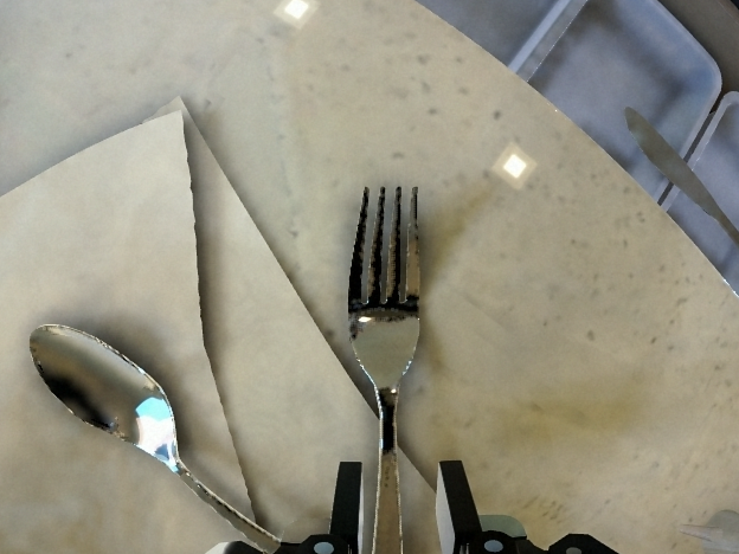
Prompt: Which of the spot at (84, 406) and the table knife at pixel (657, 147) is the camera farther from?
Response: The table knife at pixel (657, 147).

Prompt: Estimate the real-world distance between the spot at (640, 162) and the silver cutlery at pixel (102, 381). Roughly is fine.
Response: 36 cm.

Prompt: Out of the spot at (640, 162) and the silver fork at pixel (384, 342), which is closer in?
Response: The silver fork at pixel (384, 342).

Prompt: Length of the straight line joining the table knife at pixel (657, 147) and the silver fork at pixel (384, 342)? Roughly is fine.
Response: 24 cm.

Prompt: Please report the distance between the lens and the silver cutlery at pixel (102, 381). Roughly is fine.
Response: 16 cm.

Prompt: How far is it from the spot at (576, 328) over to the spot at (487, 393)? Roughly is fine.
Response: 4 cm.

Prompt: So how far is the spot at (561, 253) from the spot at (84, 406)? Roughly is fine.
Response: 20 cm.

